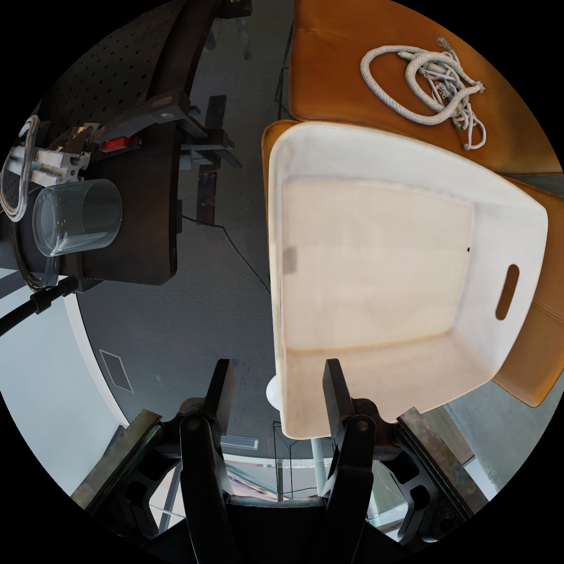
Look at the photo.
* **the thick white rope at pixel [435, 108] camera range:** 18.6 centimetres.
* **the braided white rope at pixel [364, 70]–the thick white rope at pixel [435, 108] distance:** 13.3 centimetres.
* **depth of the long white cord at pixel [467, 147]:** 19.3 centimetres.
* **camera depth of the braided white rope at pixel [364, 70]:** 17.7 centimetres.
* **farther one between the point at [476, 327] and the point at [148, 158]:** The point at [476, 327].
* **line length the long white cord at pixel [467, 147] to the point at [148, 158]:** 44.8 centimetres.
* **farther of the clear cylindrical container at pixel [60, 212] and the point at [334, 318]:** The point at [334, 318].
